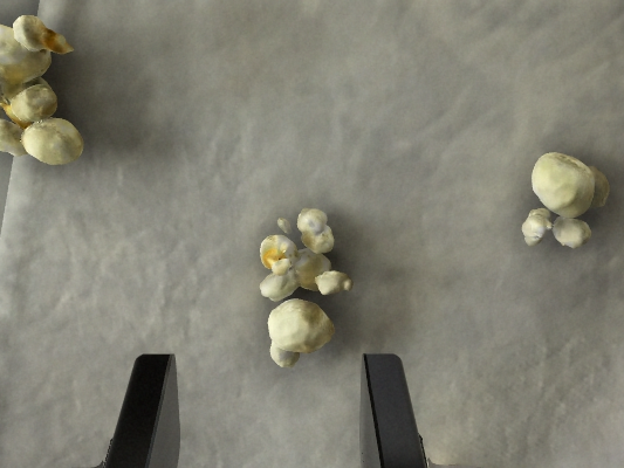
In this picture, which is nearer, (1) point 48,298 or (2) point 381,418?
(2) point 381,418

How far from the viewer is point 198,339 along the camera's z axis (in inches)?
8.40

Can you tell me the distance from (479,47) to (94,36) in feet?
0.278

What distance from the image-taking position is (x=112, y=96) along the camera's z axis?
18.5 cm

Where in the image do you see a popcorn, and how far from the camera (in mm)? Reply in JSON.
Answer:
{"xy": [33, 46], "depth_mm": 163}

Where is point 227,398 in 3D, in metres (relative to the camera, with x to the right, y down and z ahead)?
(-0.023, 0.045, 0.222)

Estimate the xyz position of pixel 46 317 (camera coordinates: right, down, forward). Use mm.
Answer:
(-69, 22, 210)

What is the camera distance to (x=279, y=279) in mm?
199

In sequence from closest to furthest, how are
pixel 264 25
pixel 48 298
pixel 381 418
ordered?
pixel 381 418 → pixel 264 25 → pixel 48 298

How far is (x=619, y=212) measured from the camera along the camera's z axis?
0.199 m

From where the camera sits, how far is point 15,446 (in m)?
0.229

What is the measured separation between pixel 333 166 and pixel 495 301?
0.055 meters

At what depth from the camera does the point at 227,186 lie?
0.640 feet

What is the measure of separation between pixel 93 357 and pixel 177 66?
83 millimetres

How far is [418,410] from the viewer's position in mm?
224

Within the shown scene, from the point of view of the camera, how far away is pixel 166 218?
198mm

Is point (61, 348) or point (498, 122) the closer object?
point (498, 122)

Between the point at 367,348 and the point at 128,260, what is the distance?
66 millimetres
